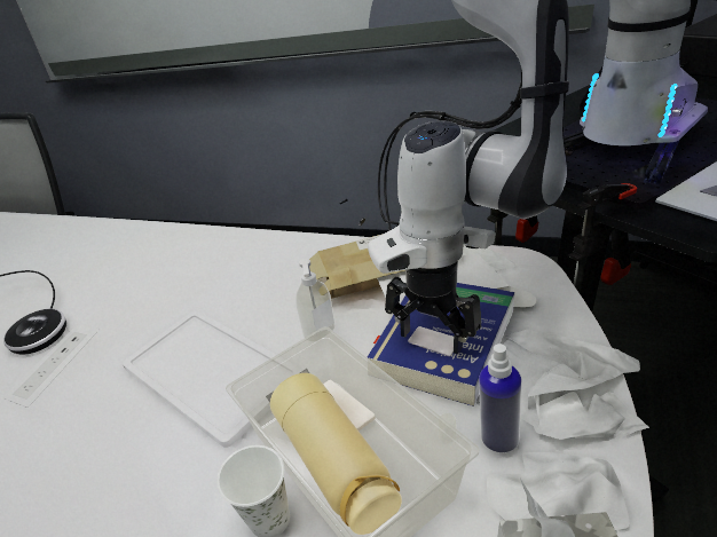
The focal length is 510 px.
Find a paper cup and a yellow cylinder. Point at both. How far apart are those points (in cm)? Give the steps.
Paper cup: pixel (262, 506), depth: about 63.0 cm
Yellow cylinder: pixel (312, 402), depth: about 74.4 cm
Gap in the image plane: about 12.5 cm
Depth gap = 74.4 - 63.0 = 11.4 cm
Total distance = sqrt(gap in the image plane^2 + depth gap^2) = sqrt(12.5^2 + 11.4^2) = 16.9 cm
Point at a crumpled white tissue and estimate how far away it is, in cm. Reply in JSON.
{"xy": [566, 363], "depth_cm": 81.9}
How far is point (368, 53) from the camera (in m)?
1.923
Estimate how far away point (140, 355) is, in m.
1.026
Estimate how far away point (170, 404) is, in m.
0.918
